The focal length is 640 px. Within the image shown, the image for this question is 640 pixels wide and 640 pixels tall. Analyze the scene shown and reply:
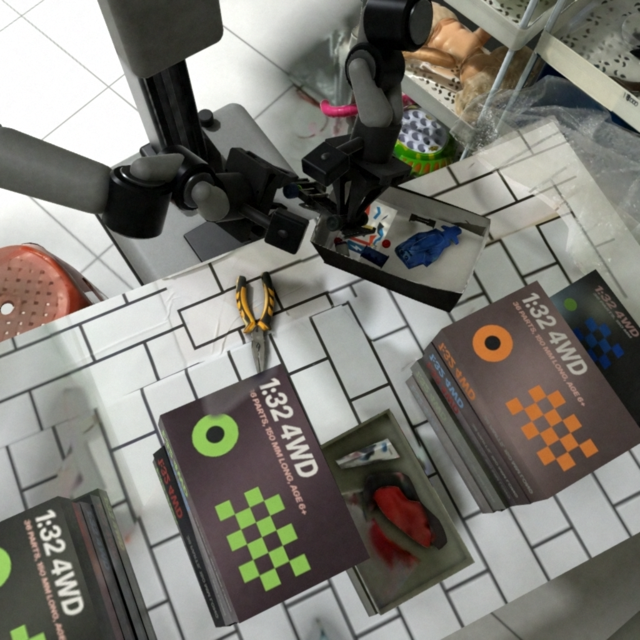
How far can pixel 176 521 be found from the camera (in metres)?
0.776

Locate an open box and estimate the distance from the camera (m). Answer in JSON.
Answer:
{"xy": [432, 287], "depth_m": 0.920}

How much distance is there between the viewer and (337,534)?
612 millimetres

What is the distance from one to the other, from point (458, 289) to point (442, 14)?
2.139 feet

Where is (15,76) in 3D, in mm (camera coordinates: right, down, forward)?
(-914, -730, 1920)

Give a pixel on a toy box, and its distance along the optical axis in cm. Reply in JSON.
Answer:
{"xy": [307, 535], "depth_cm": 61.0}

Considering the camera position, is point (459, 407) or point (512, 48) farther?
point (512, 48)

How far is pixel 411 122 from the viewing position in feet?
4.881

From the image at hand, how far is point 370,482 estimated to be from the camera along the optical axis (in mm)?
832

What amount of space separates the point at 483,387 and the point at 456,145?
3.031 feet

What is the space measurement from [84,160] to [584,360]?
1.898 ft

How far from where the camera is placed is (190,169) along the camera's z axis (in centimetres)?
67.2

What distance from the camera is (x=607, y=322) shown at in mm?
886

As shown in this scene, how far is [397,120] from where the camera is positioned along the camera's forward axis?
2.559ft

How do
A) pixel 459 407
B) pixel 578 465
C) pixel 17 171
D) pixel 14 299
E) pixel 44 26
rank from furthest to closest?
pixel 44 26 > pixel 14 299 > pixel 459 407 > pixel 578 465 > pixel 17 171

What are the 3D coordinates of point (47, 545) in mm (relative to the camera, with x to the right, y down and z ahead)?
(-283, 234, 663)

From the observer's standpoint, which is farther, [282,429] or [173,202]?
[173,202]

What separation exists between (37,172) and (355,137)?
365 millimetres

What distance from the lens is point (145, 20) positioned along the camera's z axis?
0.936 meters
